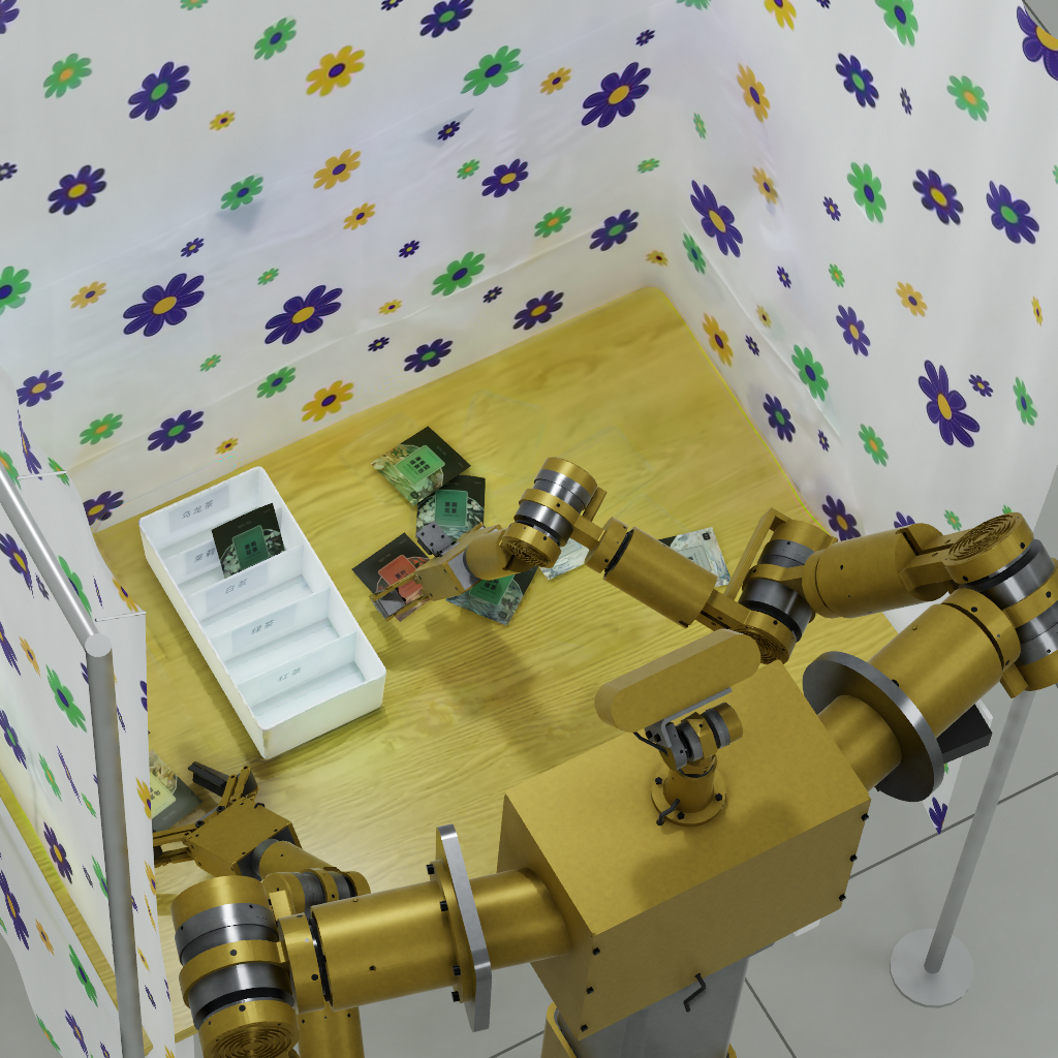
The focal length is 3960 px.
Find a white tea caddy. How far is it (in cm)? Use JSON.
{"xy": [263, 616], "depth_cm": 444.9}
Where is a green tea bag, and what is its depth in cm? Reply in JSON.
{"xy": [407, 463], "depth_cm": 462.8}
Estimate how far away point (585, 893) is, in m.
3.71
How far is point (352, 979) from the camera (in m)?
3.73
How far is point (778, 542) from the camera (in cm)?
425.5
